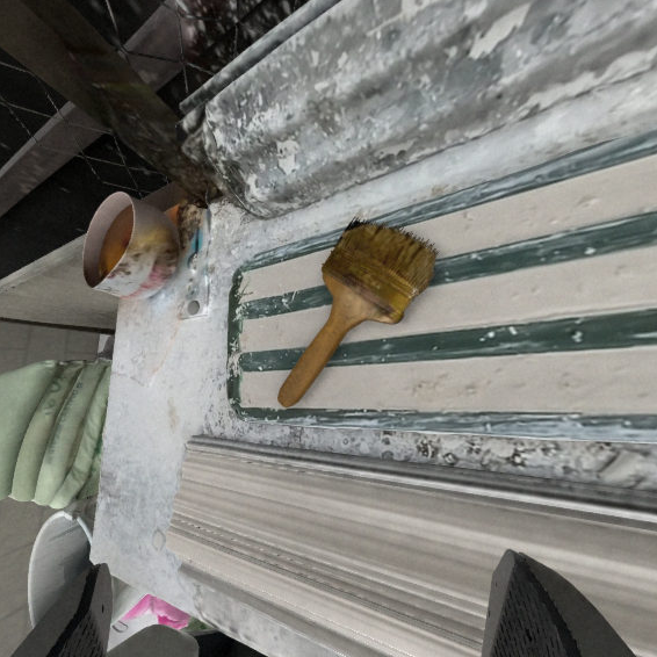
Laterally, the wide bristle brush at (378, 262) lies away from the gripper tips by 0.06 m right.
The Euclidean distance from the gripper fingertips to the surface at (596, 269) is 0.26 m.
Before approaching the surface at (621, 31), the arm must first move 0.23 m right and 0.28 m up.
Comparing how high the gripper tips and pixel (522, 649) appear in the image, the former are higher.
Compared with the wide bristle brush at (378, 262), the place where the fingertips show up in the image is lower.
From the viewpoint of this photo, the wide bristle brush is 0.21 m away.
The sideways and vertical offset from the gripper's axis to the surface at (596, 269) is 0.21 m right and 0.11 m up.
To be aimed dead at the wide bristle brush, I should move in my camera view up.
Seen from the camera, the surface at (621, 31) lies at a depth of 0.16 m.
